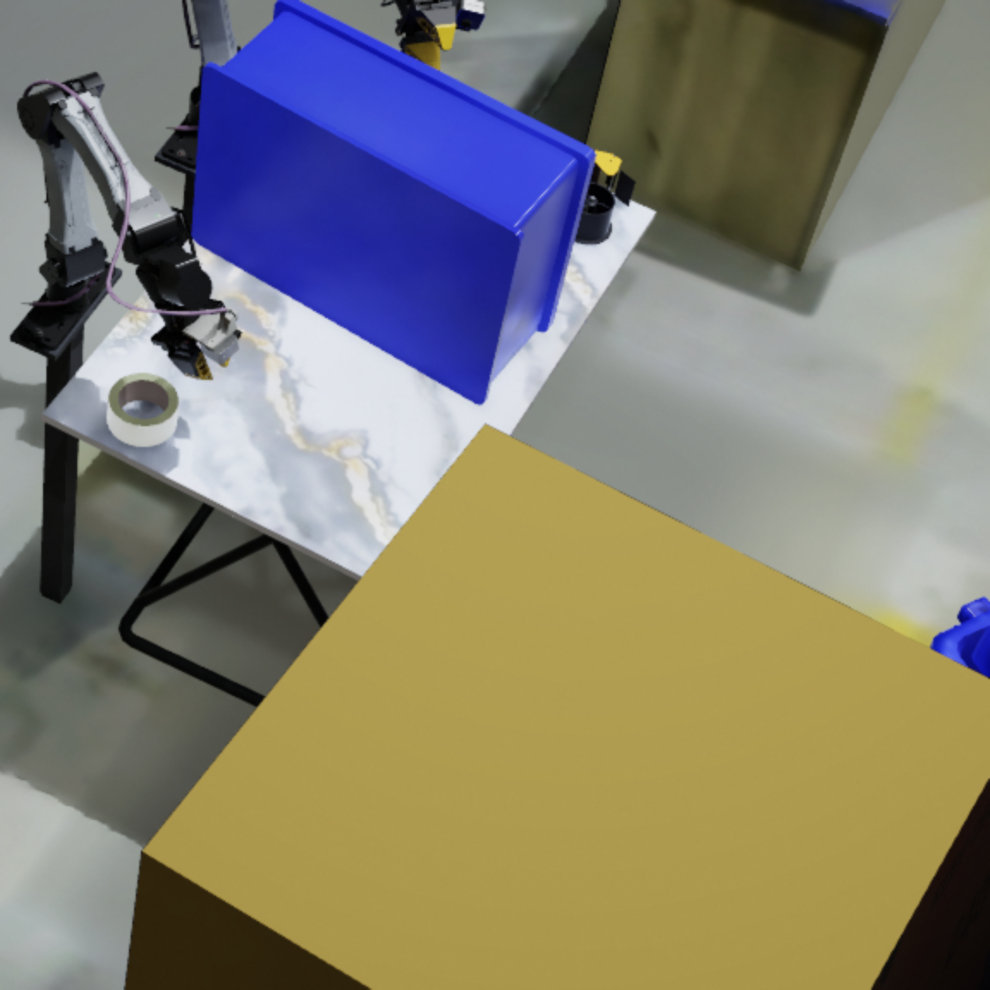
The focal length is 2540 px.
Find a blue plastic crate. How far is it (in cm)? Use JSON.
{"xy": [421, 160], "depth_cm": 367.4}
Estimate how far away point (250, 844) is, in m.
2.34
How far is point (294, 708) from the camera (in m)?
2.43
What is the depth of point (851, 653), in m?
2.56
